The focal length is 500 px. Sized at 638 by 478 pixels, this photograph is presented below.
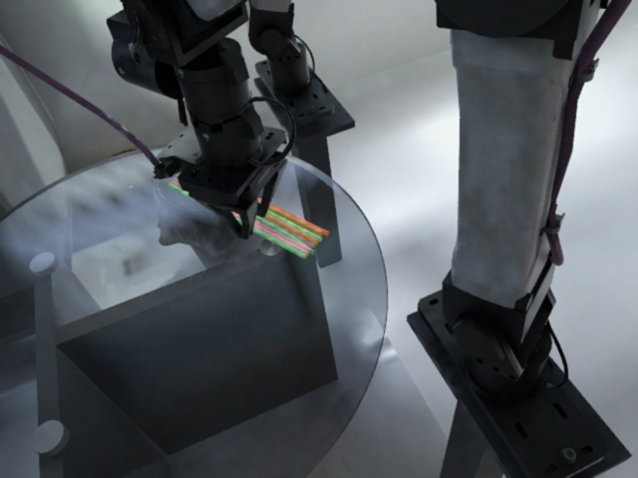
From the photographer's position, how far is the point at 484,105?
0.842 feet

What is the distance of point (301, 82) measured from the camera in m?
0.80

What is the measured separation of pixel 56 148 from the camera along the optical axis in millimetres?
1143

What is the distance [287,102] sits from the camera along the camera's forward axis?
0.79 metres

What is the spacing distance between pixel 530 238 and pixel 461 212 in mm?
45

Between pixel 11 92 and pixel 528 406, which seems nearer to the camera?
pixel 528 406

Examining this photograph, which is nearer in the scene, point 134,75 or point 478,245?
point 478,245

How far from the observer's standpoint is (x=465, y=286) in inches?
14.17

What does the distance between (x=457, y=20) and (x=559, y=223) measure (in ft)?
0.51

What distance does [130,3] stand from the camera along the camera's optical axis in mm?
343

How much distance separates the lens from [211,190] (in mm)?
454

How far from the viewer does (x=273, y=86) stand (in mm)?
811

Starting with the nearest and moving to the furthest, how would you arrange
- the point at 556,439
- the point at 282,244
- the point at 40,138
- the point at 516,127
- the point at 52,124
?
the point at 516,127, the point at 556,439, the point at 282,244, the point at 40,138, the point at 52,124

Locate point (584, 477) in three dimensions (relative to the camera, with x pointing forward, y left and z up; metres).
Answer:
(0.428, -0.226, -0.203)

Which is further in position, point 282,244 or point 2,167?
point 2,167

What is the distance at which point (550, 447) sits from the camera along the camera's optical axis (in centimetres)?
41.7

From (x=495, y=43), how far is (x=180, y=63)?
236 millimetres

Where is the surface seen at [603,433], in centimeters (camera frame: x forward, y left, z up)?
(44.9, -25.4, -17.4)

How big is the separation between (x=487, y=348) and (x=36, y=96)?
1.22 meters

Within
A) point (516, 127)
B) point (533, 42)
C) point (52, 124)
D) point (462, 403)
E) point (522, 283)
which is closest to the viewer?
point (533, 42)

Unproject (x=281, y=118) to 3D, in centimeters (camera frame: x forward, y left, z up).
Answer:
(82.0, 6.1, 19.8)

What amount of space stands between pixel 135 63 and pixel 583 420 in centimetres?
49.2

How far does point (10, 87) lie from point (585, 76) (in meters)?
1.06
